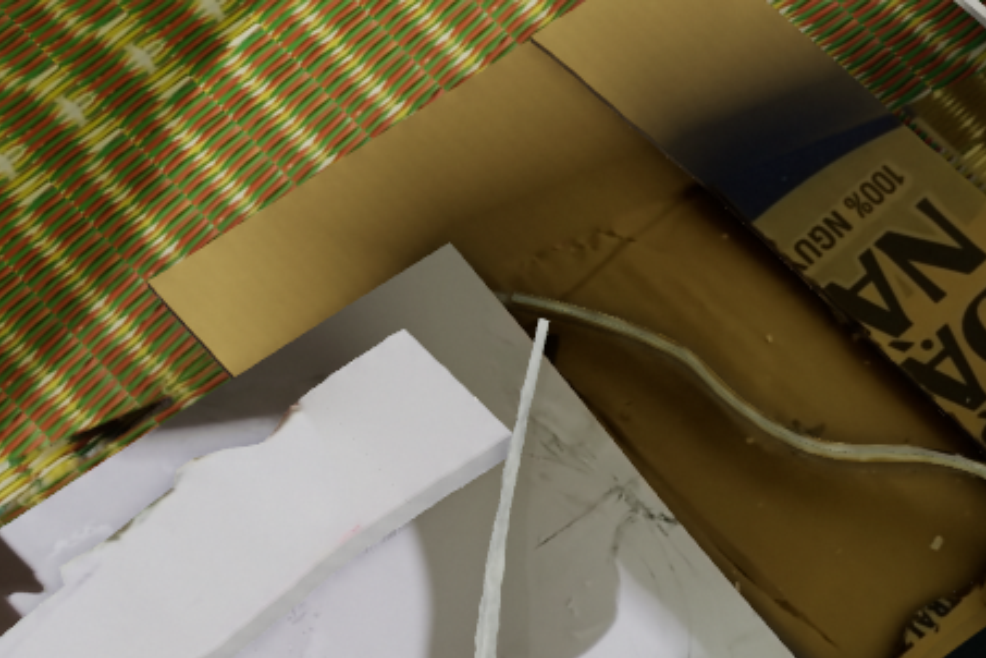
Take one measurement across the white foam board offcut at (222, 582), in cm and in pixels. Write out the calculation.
True size ≈ 7.1 cm
Edge pixels: (159, 496), (260, 635)
Size in the image = √((260 - 159)² + (635 - 496)²) = 172 px
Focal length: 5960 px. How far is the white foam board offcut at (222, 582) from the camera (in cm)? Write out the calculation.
Depth = focal length × true size / size in the image = 5960 × 7.1 / 172 = 246.0 cm
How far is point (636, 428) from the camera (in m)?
2.40
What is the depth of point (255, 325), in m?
2.42
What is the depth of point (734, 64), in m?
2.47
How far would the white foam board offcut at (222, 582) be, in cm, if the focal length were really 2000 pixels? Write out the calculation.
Depth = focal length × true size / size in the image = 2000 × 7.1 / 172 = 82.6 cm
